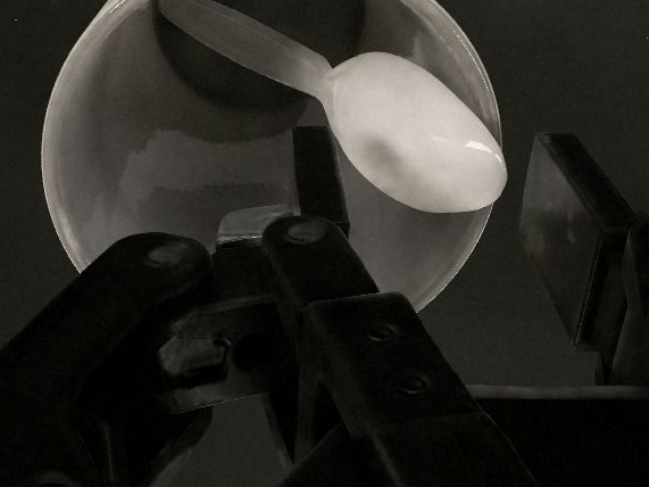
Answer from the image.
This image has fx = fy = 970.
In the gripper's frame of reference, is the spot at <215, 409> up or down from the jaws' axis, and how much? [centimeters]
down by 15.6 cm
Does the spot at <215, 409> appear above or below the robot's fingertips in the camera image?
below
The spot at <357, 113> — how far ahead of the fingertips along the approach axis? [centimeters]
2.0 cm
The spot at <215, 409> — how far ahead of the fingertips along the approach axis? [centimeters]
12.8 cm
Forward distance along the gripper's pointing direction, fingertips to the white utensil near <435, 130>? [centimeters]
0.6 cm
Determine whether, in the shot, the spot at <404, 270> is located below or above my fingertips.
below
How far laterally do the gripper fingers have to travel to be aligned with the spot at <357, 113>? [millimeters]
left by 11 mm
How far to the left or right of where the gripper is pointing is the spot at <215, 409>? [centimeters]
left by 4.7 cm
